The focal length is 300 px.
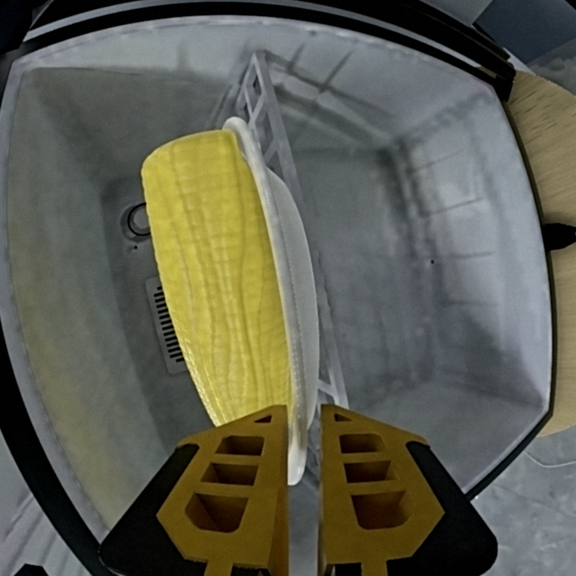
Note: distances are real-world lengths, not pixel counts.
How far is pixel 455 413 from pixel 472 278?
163 mm

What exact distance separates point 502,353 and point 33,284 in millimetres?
428

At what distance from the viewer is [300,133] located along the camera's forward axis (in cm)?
31.1

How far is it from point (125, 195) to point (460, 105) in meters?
0.398

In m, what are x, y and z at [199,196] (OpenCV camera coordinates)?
(-0.027, -0.029, 0.087)

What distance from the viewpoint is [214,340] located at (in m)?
0.104

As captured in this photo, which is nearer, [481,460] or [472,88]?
[481,460]

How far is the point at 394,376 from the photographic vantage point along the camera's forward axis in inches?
15.63

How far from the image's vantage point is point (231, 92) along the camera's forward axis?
210 mm

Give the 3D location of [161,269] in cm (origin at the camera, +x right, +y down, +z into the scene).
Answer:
(-4.8, -0.8, 10.6)

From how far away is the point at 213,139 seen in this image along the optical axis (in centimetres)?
8.2

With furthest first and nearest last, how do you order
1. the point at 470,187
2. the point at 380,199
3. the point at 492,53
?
the point at 380,199 → the point at 470,187 → the point at 492,53

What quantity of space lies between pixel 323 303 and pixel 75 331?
0.513 ft

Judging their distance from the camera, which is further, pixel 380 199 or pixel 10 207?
pixel 380 199

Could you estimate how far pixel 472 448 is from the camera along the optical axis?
215 millimetres

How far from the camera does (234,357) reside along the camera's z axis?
0.107 meters

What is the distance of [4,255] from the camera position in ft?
0.298

